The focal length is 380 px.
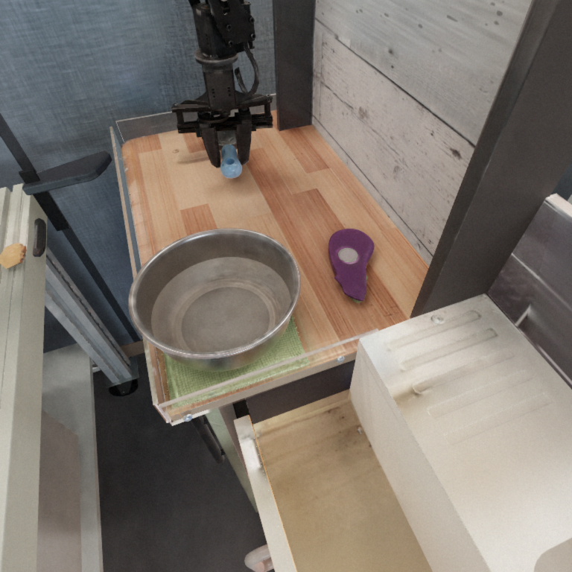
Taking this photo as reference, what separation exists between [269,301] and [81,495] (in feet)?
1.486

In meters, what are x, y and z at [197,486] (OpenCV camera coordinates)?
(-0.165, 0.375, 0.713)

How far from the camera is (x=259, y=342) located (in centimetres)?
23.8

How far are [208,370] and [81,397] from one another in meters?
0.487

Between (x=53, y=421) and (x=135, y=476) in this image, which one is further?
(x=135, y=476)

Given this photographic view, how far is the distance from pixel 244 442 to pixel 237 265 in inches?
6.01

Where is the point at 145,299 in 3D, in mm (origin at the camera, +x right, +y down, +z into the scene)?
(-104, 10, 283)

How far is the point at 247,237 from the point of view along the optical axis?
30.8 centimetres

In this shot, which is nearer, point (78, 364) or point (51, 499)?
point (51, 499)

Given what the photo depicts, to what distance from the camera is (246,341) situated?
29.4 centimetres

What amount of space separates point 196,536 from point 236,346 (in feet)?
1.809

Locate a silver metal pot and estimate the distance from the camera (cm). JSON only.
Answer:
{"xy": [186, 293], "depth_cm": 32.2}

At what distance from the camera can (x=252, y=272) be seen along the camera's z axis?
12.91 inches

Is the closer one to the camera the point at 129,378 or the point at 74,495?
the point at 74,495

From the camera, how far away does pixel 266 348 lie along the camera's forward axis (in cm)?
25.9

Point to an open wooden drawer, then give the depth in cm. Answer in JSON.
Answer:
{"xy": [260, 477], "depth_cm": 31.2}

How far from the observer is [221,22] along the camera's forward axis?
0.312 meters

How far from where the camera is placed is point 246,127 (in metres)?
0.390

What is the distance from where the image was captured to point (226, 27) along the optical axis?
1.036 ft
